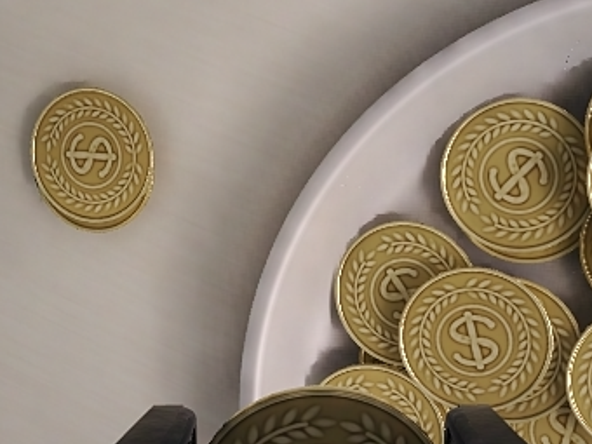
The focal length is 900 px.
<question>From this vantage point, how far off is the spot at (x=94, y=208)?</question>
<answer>around 23.1 cm</answer>
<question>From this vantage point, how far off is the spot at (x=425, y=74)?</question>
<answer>around 18.7 cm</answer>
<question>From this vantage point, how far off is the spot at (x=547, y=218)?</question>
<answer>around 19.7 cm</answer>
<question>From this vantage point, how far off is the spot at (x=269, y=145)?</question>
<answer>around 21.9 cm</answer>
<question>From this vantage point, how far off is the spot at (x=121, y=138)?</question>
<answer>around 22.6 cm</answer>
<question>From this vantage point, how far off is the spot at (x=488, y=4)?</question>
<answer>around 19.9 cm</answer>
